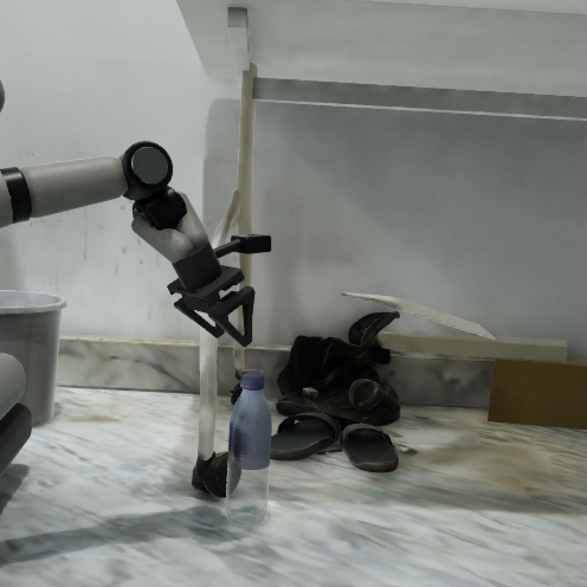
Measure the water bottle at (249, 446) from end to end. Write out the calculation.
Physical size ≈ 19.2 cm
Endpoints: (245, 526), (252, 390)
Size in pixels = √((252 − 245)² + (526 − 390)²) = 136 px
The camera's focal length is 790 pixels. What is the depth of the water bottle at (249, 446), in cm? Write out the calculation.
Depth = focal length × physical size / size in pixels = 790 × 19.2 / 136 = 111.5 cm
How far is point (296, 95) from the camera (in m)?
1.497
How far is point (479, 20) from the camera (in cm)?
111.1
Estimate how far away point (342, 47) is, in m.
1.353
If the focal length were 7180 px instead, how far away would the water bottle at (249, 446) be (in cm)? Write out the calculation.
Depth = focal length × physical size / size in pixels = 7180 × 19.2 / 136 = 1013.6 cm
